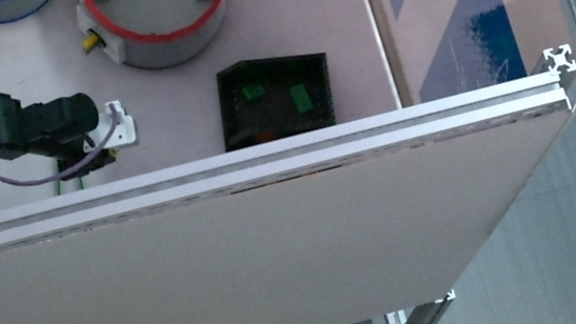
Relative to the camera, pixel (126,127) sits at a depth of 2.66 meters.
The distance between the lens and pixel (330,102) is 2.97 meters.
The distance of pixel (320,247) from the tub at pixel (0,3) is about 0.86 meters.
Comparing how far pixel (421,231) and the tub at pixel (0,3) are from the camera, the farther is the tub at pixel (0,3).
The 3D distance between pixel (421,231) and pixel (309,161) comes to 0.48 meters.
